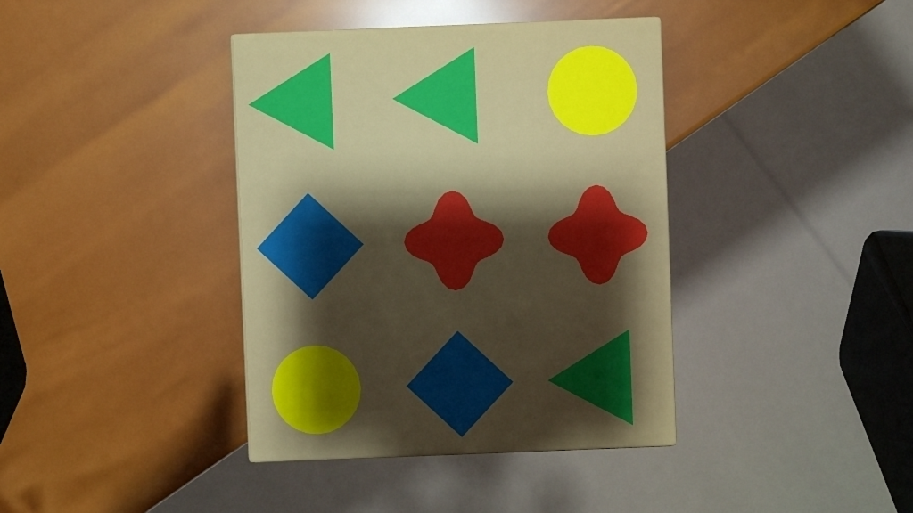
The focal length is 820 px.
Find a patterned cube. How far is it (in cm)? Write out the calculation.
Position in the image: (435, 259)
Edge pixels: (238, 248), (668, 231)
Span in pixels = √((668 - 238)² + (248 - 231)²) = 430 px
Actual span ≈ 5.5 cm
Depth = focal length · actual span / span in pixels = 820 · 5.5 / 430 = 10.5 cm
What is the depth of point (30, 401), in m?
0.160
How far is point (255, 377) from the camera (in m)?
0.104
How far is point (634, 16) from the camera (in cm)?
15.8
